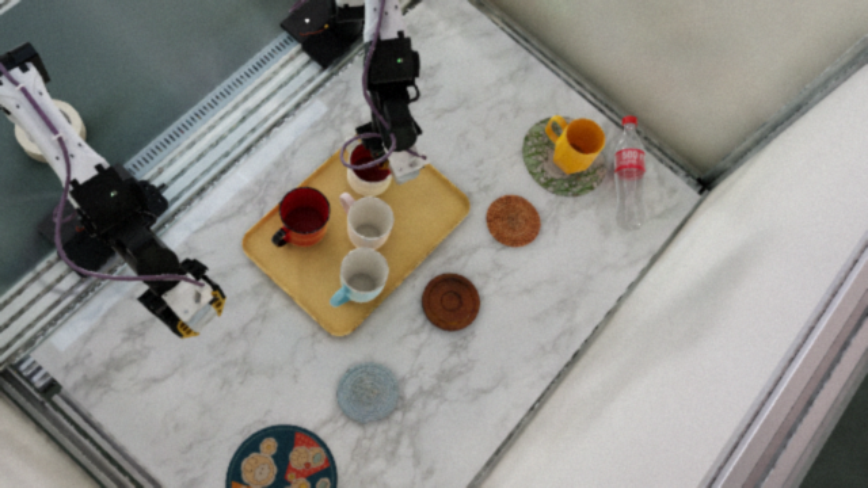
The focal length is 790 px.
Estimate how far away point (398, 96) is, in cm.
126.0
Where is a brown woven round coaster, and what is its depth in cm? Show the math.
Position in the image: (506, 221)
Endpoints: (493, 201), (532, 241)
Apparent size = √((532 − 493)² + (241 − 201)²) = 56 px
Real size ≈ 10.9 cm
Depth = focal length × real size / apparent size = 790 × 10.9 / 56 = 153.8 cm
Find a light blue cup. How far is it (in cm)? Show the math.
Position in the image: (372, 277)
Endpoints: (355, 300), (371, 249)
Apparent size = √((371 − 355)² + (300 − 249)²) = 53 px
Real size ≈ 9.6 cm
Depth = focal length × real size / apparent size = 790 × 9.6 / 53 = 143.1 cm
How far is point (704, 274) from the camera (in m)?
1.08
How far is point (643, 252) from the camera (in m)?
1.57
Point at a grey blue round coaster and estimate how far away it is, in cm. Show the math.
Position in the image: (373, 382)
Endpoints: (340, 406), (395, 378)
Apparent size = √((395 − 340)² + (406 − 378)²) = 62 px
Real size ≈ 10.8 cm
Depth = focal length × real size / apparent size = 790 × 10.8 / 62 = 137.6 cm
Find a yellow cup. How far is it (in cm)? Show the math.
Position in the image: (578, 140)
Endpoints: (556, 146), (604, 133)
Apparent size = √((604 − 556)² + (146 − 133)²) = 50 px
Real size ≈ 9.6 cm
Depth = focal length × real size / apparent size = 790 × 9.6 / 50 = 151.7 cm
